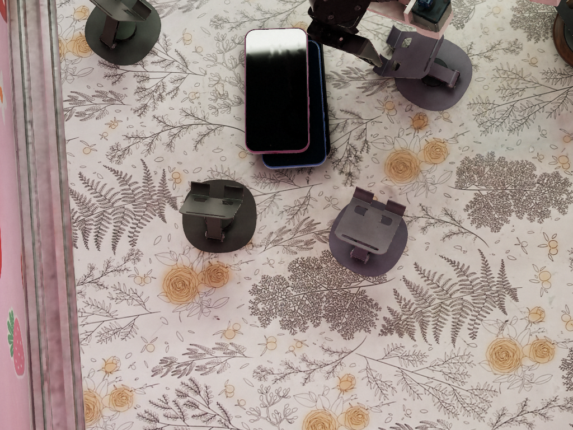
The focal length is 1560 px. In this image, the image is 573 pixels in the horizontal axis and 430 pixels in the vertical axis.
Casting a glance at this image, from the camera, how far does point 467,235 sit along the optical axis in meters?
1.734

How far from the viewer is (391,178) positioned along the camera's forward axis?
1.750m

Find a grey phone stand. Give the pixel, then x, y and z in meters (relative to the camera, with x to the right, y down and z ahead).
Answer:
[369, 240], at (0.087, 0.027, 1.641)

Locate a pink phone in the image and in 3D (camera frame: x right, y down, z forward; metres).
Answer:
[282,89], at (-0.005, -0.140, 1.745)

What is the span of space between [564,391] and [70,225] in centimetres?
58.3

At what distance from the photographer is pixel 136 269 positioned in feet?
5.734

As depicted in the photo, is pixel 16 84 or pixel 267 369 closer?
pixel 267 369

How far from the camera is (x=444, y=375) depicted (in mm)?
1708

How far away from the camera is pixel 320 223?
1.746 meters

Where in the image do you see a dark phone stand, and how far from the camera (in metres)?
(207, 215), 1.629 metres

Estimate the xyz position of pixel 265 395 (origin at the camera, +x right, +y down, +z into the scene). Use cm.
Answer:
(-2.3, 19.7, 171.5)

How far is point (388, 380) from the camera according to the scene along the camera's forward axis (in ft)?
5.612

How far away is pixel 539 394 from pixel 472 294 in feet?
0.428

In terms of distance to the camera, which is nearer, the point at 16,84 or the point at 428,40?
the point at 428,40

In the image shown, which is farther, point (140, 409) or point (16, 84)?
point (16, 84)

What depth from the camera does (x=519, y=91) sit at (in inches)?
69.29

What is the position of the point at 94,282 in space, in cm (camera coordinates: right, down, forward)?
(-21.5, 7.5, 174.8)

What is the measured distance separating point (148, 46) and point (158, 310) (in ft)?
0.999

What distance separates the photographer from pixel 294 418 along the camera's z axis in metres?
1.709

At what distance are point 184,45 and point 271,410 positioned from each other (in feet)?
1.404
